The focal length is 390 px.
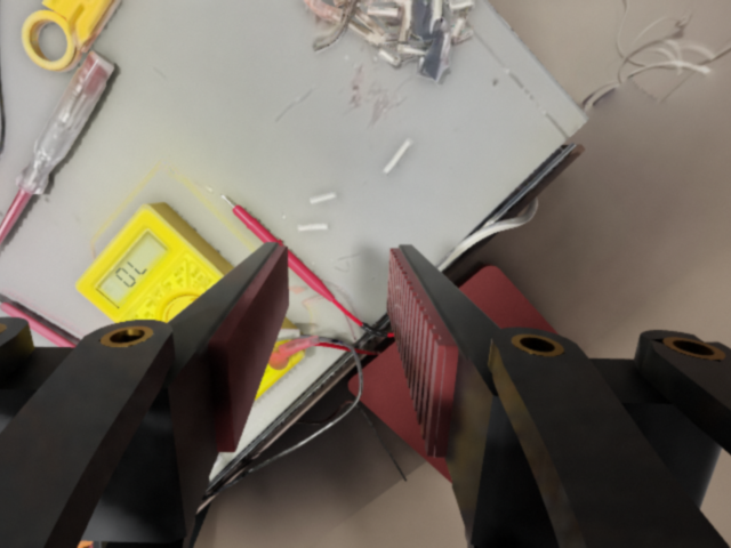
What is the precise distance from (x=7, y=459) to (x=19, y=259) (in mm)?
280

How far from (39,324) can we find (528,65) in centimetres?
32.7

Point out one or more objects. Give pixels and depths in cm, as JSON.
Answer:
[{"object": "yellow wire stripper", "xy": [71, 19], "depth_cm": 18.9}, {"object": "red screwdriver", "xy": [32, 321], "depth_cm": 23.2}, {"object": "red multimeter probe", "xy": [305, 274], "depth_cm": 23.3}]

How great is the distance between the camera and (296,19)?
0.659 feet

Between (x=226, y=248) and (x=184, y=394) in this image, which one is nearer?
(x=184, y=394)

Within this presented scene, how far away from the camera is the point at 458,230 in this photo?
237mm

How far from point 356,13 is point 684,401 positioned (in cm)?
21.3

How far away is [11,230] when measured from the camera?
225 mm

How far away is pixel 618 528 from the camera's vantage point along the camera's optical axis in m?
0.026

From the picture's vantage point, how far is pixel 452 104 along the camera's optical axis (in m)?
0.216

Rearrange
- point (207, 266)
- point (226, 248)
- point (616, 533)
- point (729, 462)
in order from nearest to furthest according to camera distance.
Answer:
point (616, 533) → point (207, 266) → point (226, 248) → point (729, 462)

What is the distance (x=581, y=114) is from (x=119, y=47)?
9.94 inches

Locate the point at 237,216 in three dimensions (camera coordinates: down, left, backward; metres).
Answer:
(-0.034, 0.076, -0.222)

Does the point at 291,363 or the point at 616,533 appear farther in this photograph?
the point at 291,363

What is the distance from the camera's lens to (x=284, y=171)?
0.223 m

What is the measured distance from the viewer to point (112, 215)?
0.225m

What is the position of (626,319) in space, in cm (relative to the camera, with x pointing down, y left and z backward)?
(11.0, -63.3, -100.6)

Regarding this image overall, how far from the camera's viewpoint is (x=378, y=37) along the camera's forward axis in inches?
7.91
